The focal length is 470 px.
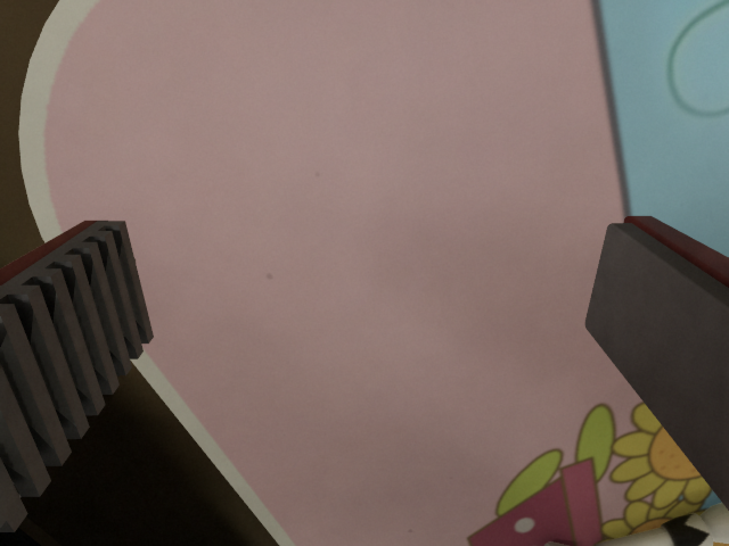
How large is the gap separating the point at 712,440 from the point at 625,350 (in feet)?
0.056

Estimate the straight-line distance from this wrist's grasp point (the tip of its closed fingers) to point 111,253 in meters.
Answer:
0.036

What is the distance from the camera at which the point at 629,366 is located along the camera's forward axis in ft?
0.207

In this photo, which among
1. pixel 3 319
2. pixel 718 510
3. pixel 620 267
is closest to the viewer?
pixel 3 319

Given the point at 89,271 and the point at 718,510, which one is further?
the point at 718,510

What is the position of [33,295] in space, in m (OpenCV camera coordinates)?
(-0.034, 0.002, 0.049)

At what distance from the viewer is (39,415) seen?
0.163 ft

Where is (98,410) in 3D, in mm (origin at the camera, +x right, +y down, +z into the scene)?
(-34, 18, 60)

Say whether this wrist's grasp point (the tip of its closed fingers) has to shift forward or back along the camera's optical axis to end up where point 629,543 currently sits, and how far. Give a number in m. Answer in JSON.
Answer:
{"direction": "forward", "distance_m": 0.159}

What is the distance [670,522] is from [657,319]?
0.800 ft

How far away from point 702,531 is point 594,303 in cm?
23.3

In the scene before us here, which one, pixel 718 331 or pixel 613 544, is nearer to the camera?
pixel 718 331

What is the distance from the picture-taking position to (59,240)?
0.062 metres

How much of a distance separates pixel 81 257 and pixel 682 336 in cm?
7.2

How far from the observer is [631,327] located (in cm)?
6.3

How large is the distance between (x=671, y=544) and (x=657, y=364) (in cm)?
23.9

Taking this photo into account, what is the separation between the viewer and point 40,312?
0.163 ft

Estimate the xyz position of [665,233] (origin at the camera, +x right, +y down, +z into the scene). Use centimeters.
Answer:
(4.0, -0.5, 6.2)

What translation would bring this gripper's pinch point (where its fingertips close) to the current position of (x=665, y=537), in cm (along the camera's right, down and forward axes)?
(14.7, 12.9, 15.7)

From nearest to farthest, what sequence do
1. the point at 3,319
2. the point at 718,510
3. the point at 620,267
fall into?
the point at 3,319, the point at 620,267, the point at 718,510

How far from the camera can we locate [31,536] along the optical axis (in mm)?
291

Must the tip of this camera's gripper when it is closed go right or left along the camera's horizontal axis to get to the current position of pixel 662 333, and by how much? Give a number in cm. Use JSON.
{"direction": "right", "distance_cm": 3.5}

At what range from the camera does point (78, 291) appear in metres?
0.057

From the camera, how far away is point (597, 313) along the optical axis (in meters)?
0.072

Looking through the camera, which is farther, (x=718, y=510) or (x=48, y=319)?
(x=718, y=510)

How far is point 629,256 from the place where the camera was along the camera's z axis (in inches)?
2.48
